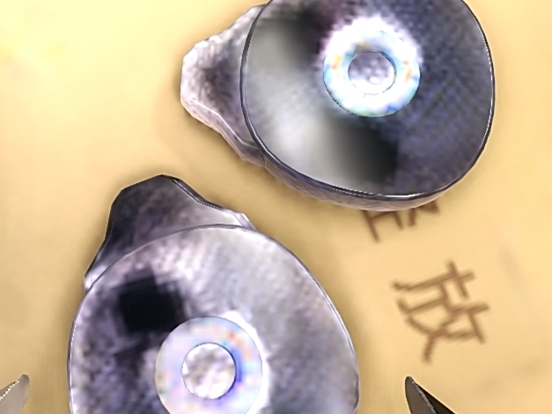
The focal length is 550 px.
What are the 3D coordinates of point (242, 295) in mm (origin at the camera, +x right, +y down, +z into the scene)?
(-8, 22, 135)

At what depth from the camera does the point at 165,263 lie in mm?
137

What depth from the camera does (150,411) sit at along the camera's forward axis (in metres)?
0.129

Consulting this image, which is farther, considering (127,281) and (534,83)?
(534,83)

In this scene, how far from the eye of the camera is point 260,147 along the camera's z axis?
145 mm

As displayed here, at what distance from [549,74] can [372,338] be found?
0.318 ft

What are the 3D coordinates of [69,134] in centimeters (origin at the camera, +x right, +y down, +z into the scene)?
(-6.1, -2.1, 15.9)

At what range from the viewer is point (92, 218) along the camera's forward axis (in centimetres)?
15.4

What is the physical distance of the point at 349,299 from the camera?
6.00 inches

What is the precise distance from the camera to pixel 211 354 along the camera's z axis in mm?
132

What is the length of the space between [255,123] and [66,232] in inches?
2.44

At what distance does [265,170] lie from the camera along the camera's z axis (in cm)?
15.9

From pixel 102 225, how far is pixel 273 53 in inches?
2.68

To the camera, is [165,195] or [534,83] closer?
[165,195]

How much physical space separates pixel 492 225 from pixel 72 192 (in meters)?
0.121

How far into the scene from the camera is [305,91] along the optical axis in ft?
0.482

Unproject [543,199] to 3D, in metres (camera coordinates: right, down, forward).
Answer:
(0.077, -0.002, 0.161)

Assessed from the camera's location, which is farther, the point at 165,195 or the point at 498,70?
the point at 498,70

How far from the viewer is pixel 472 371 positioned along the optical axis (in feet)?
0.492

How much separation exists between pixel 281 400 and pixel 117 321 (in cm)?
4.4

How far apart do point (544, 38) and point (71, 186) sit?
5.91 inches
